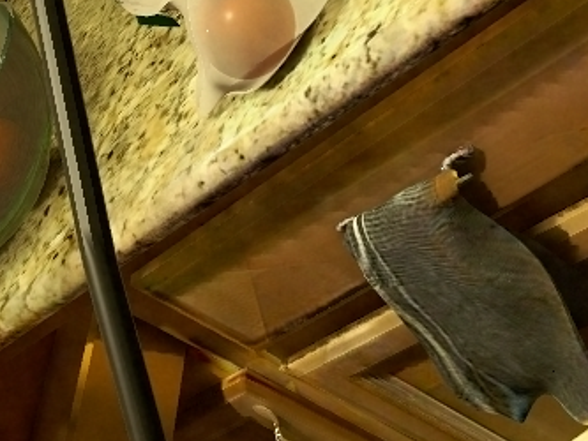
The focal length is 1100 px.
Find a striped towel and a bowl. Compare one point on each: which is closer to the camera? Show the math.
Striped towel: at (417, 247), depth ≈ 74.5 cm
Bowl: at (0, 170), depth ≈ 84.7 cm
Comparison: 74.5 < 84.7
Answer: striped towel
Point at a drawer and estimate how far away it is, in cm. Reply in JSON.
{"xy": [491, 108], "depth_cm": 70.8}
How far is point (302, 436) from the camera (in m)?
1.076
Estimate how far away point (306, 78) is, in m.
0.686
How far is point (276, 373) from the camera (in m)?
1.022
